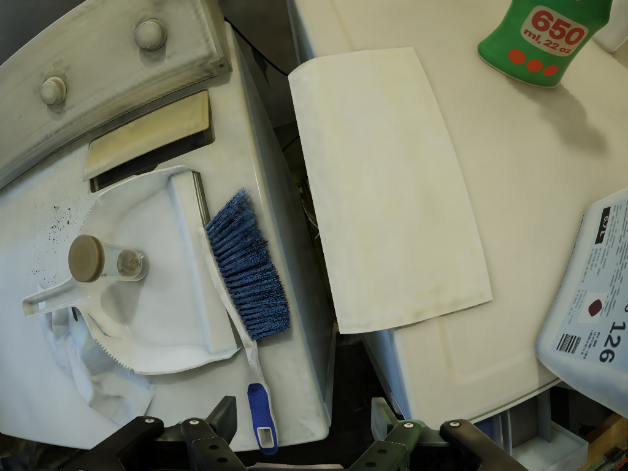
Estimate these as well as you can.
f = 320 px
The distance between the camera and the white sheet @ (422, 206) comes out to 11in.
Looking through the camera, the lint filter lid @ (130, 135) is about 16in away.
In the real scene, the appliance knob @ (146, 38) and the white sheet @ (422, 206) are separated by 15in, point to point.
Of the pair the spot at (40, 15) and the spot at (223, 314), the one farther out is the spot at (40, 15).
By my estimate, the blue brush @ (216, 249) is 14in from the camera.
